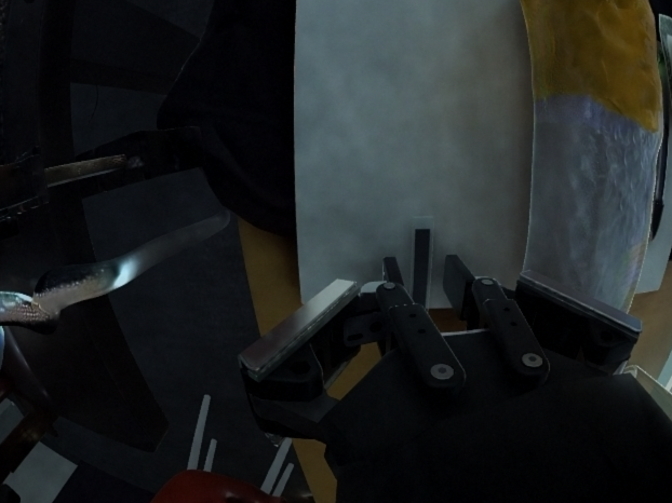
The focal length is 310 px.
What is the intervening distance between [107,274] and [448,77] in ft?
0.62

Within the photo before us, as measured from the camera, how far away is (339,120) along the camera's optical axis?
0.15m

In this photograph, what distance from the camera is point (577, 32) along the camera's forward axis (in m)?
0.08

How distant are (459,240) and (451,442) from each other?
144mm

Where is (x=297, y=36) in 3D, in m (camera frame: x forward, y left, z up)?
(0.134, 0.021, 0.111)

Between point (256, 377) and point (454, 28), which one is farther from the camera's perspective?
point (454, 28)

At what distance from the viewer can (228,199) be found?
0.17m

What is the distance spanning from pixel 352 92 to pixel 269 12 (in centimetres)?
7.0

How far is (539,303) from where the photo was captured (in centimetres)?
10.5

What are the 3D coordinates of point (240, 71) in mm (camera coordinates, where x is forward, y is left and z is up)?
(147, 55, 99)

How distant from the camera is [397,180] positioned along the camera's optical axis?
15.8 centimetres

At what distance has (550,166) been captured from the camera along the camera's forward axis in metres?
0.11

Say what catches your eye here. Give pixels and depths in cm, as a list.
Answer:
- long translucent tube [590,229]: 9.9 cm

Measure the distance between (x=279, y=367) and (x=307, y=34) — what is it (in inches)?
6.04

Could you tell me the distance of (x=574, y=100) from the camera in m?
0.09

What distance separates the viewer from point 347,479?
0.164 feet

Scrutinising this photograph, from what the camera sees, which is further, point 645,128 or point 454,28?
point 454,28

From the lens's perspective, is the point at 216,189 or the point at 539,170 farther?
the point at 216,189
